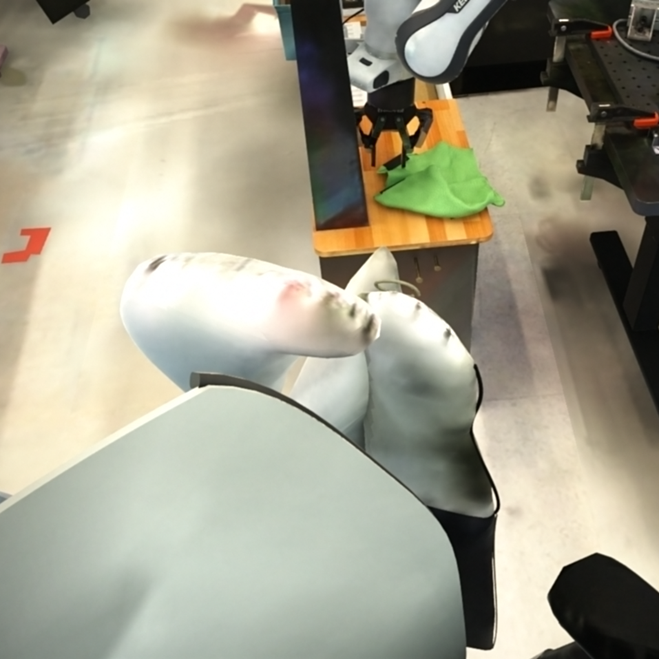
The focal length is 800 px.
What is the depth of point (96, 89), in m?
2.610
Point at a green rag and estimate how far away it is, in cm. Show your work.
Position in the image: (443, 174)
Endpoints: (378, 170), (490, 186)
Size in pixels = √((490 − 378)² + (186 − 170)²) = 113 px
True size ≈ 20.0 cm
Depth = focal length × true size / size in pixels = 800 × 20.0 / 113 = 141.6 cm
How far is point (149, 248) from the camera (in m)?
2.113
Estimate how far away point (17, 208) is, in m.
2.228
